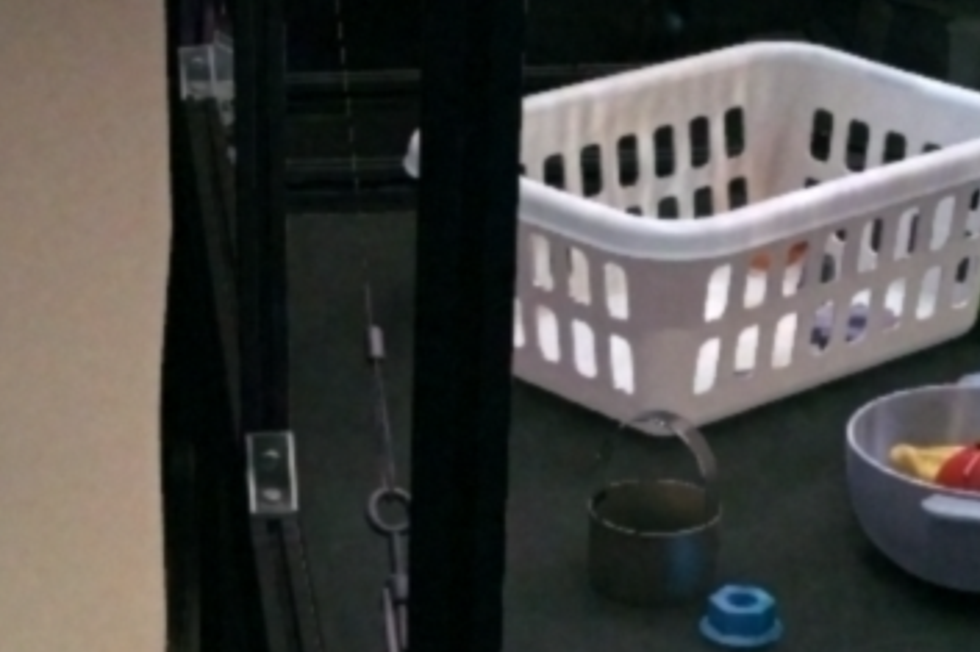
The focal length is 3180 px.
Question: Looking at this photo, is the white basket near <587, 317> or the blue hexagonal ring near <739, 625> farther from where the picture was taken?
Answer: Seen from the camera, of the white basket near <587, 317> and the blue hexagonal ring near <739, 625> the further one is the white basket.

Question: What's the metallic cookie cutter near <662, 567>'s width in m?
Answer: The estimated width of the metallic cookie cutter near <662, 567> is 0.06 meters.

